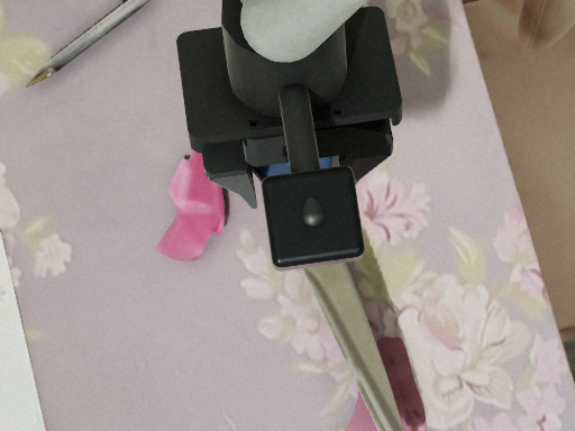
Does the spot at (558, 183) appear deeper in the image than the crumpled pink scrap at pixel (200, 205)?
Yes
Now find how far the spot at (445, 253) is from the blue handled scissors at pixel (343, 291). I need it in inches.
2.9 inches
20 inches: is the spot at (102, 328) farther than that from the camera?
Yes
Estimate, in the real 3D scene, the distance from the crumpled pink scrap at pixel (200, 205) to the ballpoint pen at pixel (135, 6). I need it in inches.
4.7 inches
